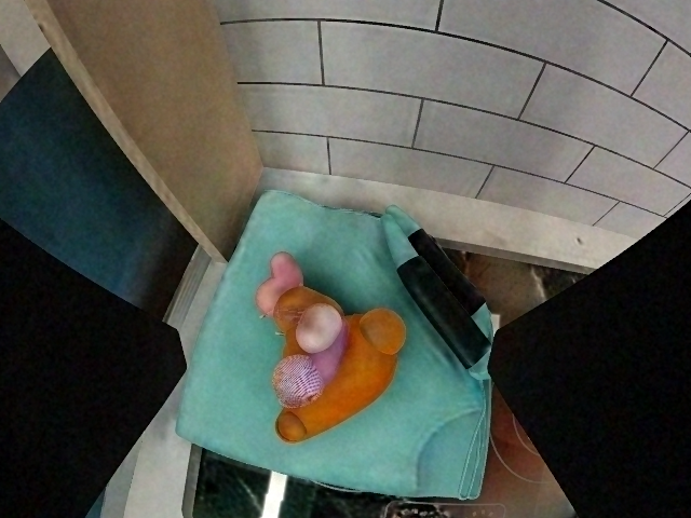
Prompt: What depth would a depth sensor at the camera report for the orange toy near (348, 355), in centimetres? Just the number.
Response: 12.0

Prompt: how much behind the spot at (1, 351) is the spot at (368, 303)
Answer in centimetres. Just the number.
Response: 13.3

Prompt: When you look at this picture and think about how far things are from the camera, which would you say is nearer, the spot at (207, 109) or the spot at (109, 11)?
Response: spot at (109, 11)

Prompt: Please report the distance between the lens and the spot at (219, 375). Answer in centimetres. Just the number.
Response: 15.0

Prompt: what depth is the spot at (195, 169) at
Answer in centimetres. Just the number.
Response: 13.6

